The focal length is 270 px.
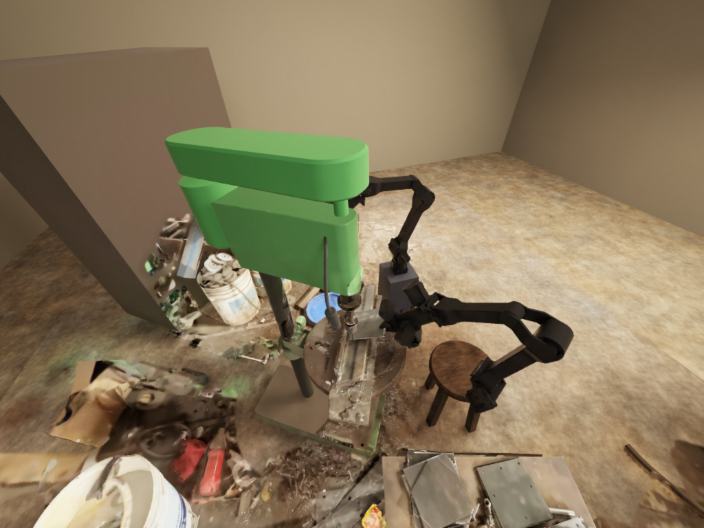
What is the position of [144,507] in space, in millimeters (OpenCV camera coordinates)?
(-693, 810, 917)

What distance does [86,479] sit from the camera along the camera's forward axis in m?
0.932

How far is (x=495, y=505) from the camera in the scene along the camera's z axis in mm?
652

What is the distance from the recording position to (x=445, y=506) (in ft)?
2.128

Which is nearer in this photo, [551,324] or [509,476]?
[551,324]

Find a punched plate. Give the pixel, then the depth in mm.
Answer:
(514,480), 687 mm

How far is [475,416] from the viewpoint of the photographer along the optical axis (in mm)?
1193

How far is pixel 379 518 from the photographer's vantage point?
1033 millimetres

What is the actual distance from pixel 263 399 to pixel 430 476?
94.1cm

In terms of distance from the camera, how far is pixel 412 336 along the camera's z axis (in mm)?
828

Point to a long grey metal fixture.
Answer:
(344,410)

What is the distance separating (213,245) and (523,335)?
2.719ft

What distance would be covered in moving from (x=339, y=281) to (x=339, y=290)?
3.9 centimetres

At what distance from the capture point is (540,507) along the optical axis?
0.646 m

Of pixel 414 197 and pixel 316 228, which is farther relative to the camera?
pixel 414 197

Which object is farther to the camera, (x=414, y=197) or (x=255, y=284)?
(x=255, y=284)

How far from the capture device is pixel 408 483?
682mm

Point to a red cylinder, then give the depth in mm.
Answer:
[205,489], 1108 mm

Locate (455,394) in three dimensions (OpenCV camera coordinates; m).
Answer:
(0.398, 0.501, 1.058)

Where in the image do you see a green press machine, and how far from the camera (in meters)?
(265, 168), 0.532 meters

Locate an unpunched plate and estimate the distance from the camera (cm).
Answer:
[433,489], 67.3 cm

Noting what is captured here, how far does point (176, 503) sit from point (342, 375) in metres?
0.813
